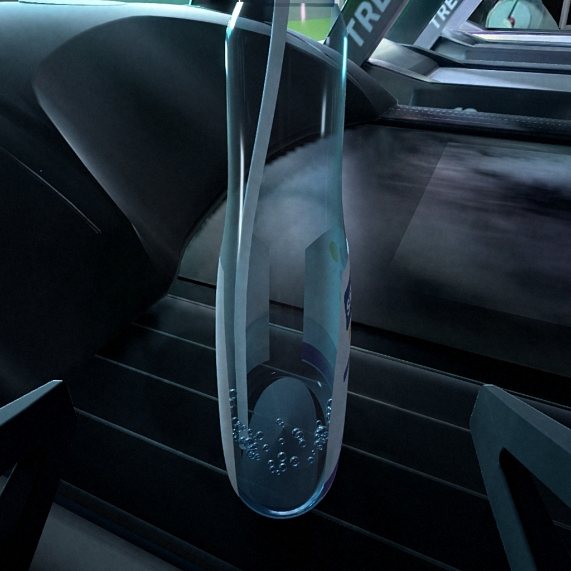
Getting the TCP in line with the clear spray bottle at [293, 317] takes 0.5 centimeters right and 0.9 centimeters up.
From the current fingertip position, the spot at [225, 445] is reached by moving 2.0 centimeters left, 5.7 centimeters down and 3.5 centimeters forward.
Aligning the claw with the spot at [349, 285] in the tool frame takes 2.4 centimeters right and 0.6 centimeters up.
From the hand's current position, the spot at [342, 370] is to the right.
To be level with the clear spray bottle, the gripper must still advance 2.4 centimeters.
